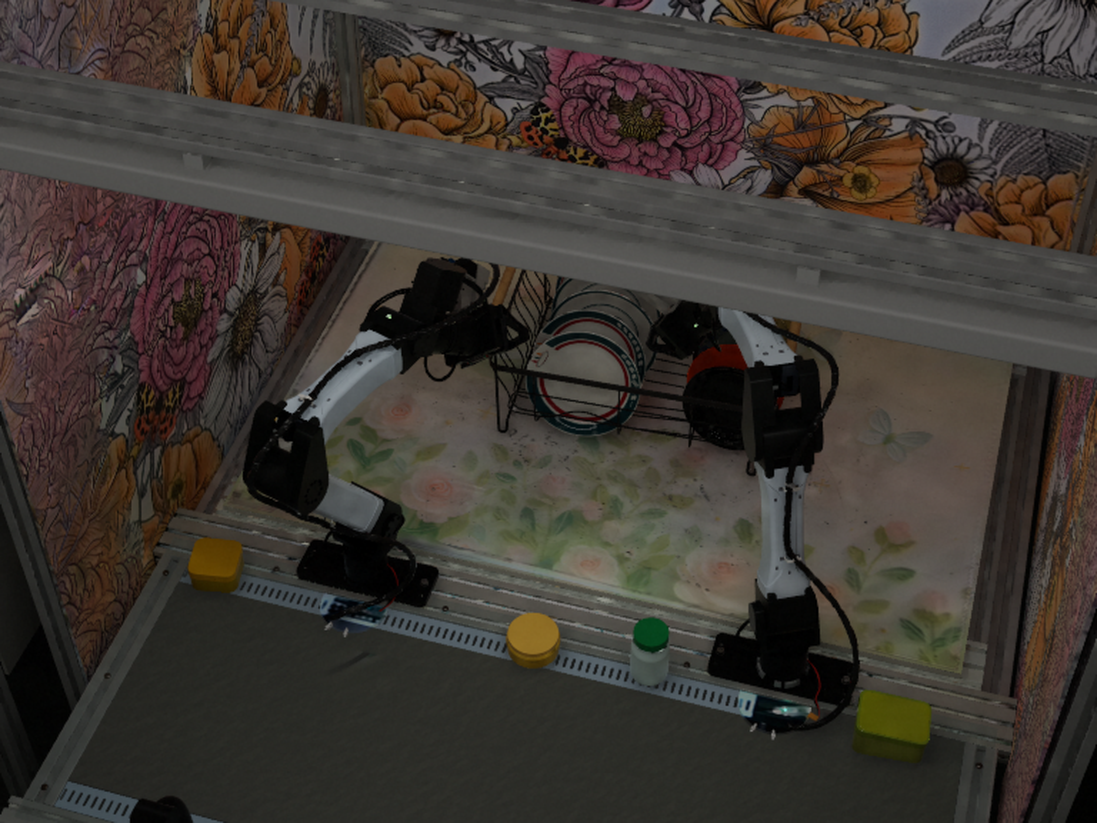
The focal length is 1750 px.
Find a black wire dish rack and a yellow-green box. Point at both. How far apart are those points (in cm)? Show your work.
Black wire dish rack: at (677, 397), depth ≈ 259.7 cm
Yellow-green box: at (887, 750), depth ≈ 231.0 cm
Gap in the image plane ≈ 53.4 cm
Depth gap = 259.7 - 231.0 = 28.7 cm
Distance = √(gap in the image plane² + depth gap²) = √(53.4² + 28.7²) = 60.6 cm
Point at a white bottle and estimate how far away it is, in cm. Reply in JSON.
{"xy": [640, 660], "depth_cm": 236.3}
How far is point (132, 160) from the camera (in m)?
1.70
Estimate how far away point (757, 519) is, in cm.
261.7
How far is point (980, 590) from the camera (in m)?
2.54
